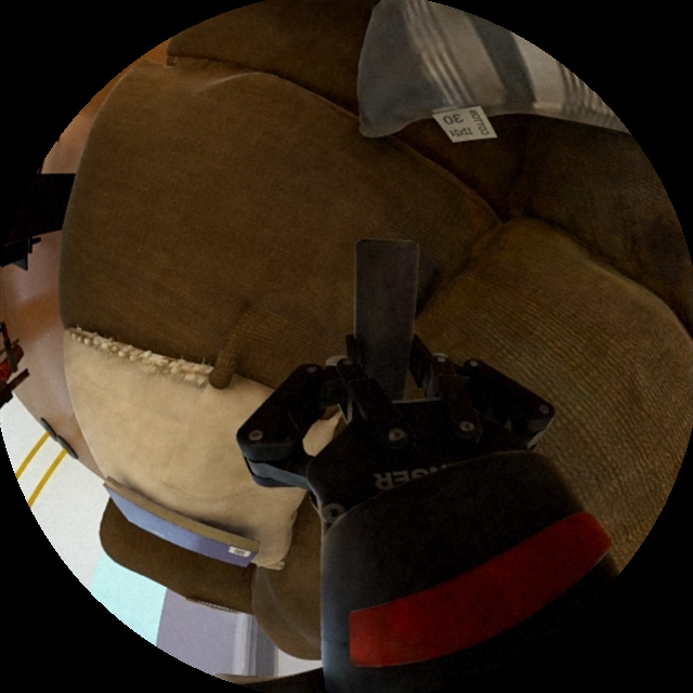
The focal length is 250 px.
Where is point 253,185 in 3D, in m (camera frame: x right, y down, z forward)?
(-0.093, -0.162, 0.198)

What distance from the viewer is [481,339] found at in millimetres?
174

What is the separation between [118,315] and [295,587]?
57.6 cm

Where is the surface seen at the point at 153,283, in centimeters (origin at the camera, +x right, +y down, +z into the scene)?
(-24.0, -7.9, 23.1)

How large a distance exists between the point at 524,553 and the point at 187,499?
1.005 feet

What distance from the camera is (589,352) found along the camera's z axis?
0.335ft

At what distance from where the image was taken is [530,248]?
0.577ft

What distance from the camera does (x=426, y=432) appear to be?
0.08 metres

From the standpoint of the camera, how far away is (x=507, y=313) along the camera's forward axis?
0.527ft

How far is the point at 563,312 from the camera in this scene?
0.12 meters

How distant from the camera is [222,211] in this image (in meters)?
0.21

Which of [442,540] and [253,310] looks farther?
[253,310]

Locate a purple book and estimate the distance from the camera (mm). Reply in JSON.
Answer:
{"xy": [131, 502], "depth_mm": 183}

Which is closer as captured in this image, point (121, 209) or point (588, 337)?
point (588, 337)

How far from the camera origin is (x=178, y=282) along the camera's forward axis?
0.24 metres

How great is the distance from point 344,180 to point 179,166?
183mm

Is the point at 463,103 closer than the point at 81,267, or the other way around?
the point at 463,103
